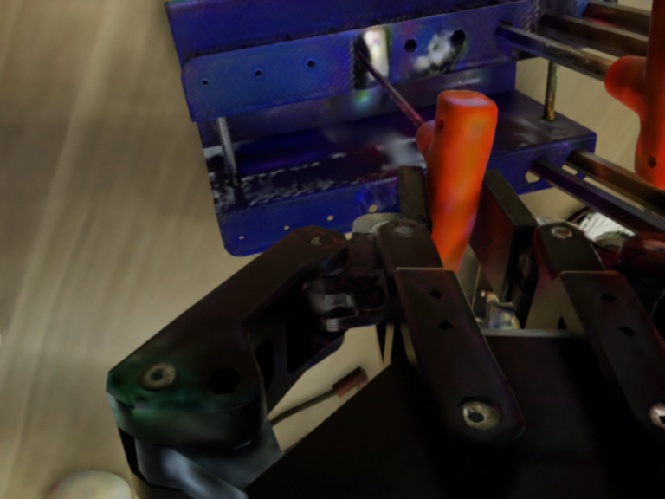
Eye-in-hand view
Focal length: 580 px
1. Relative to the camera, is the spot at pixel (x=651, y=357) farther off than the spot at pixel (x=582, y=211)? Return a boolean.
false
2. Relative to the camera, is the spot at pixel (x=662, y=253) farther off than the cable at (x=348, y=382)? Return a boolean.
false
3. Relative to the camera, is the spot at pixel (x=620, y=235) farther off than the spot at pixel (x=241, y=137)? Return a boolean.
true
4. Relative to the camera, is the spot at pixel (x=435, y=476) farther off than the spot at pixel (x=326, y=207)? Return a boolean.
false
